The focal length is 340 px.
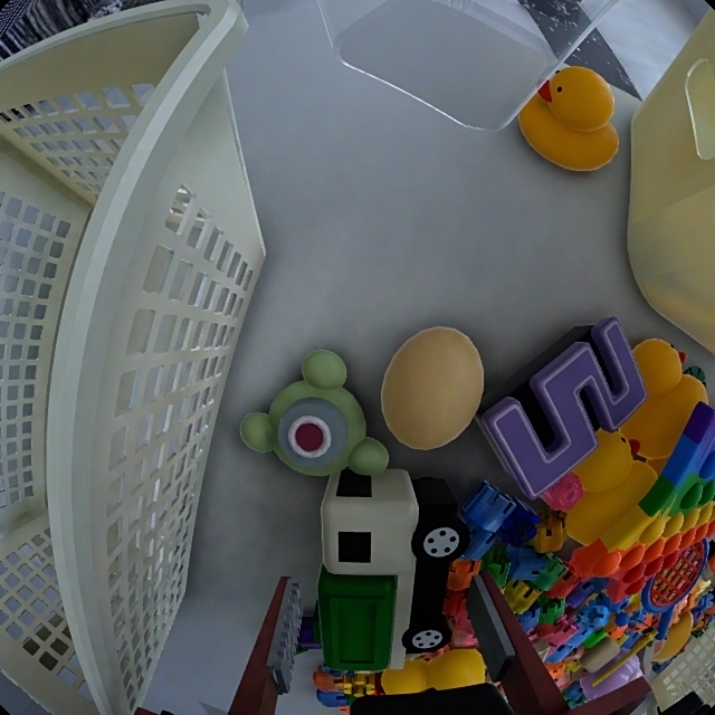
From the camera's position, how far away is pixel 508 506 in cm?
12.4

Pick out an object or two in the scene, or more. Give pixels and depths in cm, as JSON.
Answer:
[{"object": "pale green toy", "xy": [329, 413], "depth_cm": 12.0}, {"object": "cream mesh basket", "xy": [154, 371], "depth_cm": 13.9}, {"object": "beige toy egg", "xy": [444, 385], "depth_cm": 10.3}, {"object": "purple number toy", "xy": [578, 377], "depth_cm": 10.6}]

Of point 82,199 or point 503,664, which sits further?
point 82,199

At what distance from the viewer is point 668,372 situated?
108mm

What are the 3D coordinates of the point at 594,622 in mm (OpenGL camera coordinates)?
(137, -154, -122)

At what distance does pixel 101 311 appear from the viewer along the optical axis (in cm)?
3.5

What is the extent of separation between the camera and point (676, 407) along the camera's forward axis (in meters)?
0.103

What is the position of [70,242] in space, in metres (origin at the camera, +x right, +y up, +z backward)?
(-0.155, 0.062, -0.133)

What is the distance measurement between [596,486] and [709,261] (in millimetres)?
102

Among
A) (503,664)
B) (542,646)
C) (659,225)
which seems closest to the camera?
(503,664)

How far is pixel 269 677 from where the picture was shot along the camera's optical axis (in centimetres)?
6.4

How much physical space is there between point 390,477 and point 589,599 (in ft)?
0.532

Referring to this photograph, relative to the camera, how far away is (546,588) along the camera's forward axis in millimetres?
124

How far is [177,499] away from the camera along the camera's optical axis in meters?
0.107

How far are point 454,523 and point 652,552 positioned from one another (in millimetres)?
103

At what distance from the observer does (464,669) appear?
0.114 m

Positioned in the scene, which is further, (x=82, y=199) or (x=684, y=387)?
(x=82, y=199)

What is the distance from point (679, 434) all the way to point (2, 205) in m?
0.319
